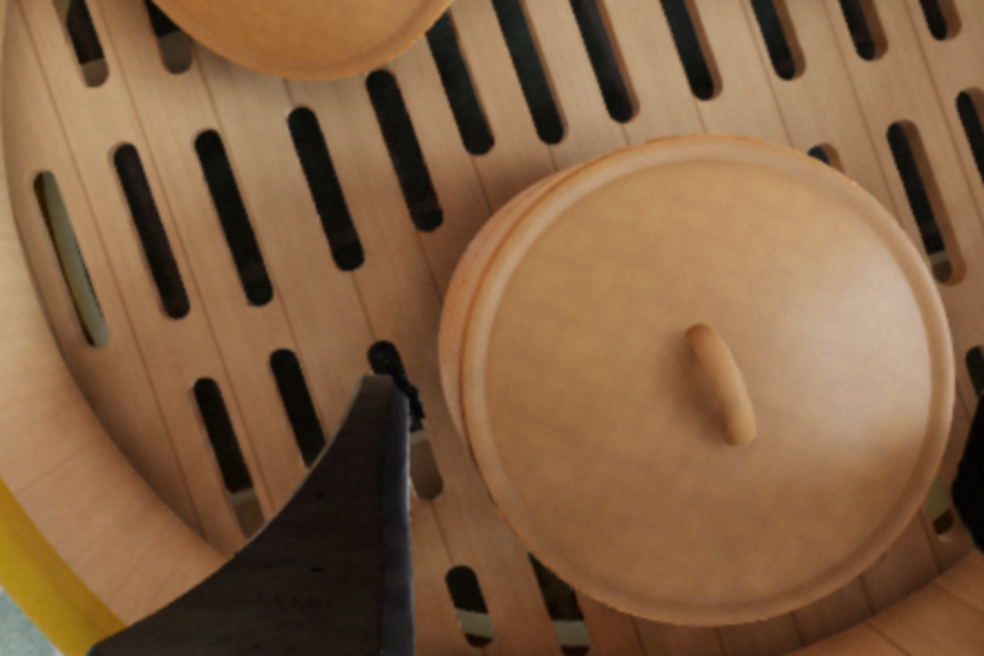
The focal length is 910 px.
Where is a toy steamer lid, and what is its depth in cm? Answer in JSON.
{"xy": [618, 341], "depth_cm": 11.0}
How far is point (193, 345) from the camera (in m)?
0.159
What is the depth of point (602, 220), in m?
0.113
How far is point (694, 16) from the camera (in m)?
0.159
